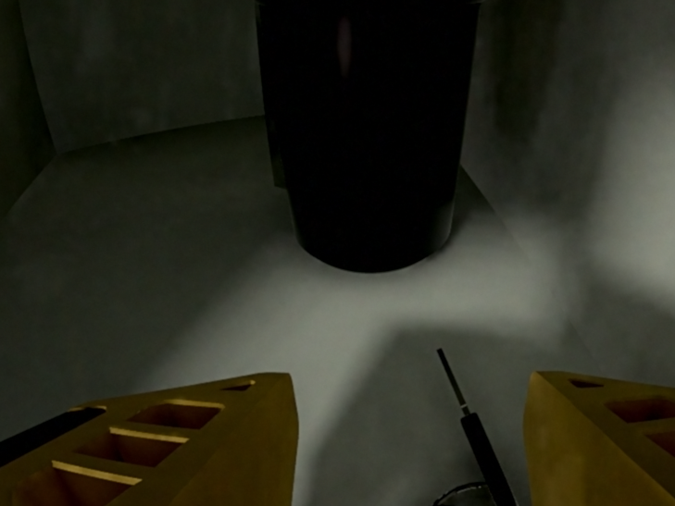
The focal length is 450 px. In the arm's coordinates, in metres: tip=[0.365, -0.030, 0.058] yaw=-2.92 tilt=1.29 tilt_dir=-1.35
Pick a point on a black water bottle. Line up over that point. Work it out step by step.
Black water bottle: pixel (366, 4)
Spot straight below the gripper: (405, 486)
Error right in the picture ≈ -0.013 m
Error up in the picture ≈ 0.076 m
Picture right, in the arm's axes = (cos(yaw), sin(yaw)) = (cos(-2.92), sin(-2.92)) = (-0.976, -0.220)
Picture up, in the arm's axes = (-sin(yaw), cos(yaw)) = (0.220, -0.976)
Move = error right × picture right + error up × picture up = -0.013 × (-0.976, -0.220) + 0.076 × (0.220, -0.976) = (0.029, -0.071) m
New position = tip + move = (0.365, -0.030) + (0.029, -0.071) = (0.394, -0.101) m
Length of the move = √(0.029² + (-0.071)²) = 0.077 m
Lined up already (within 0.02 m)? 0.077 ≥ 0.02, so no
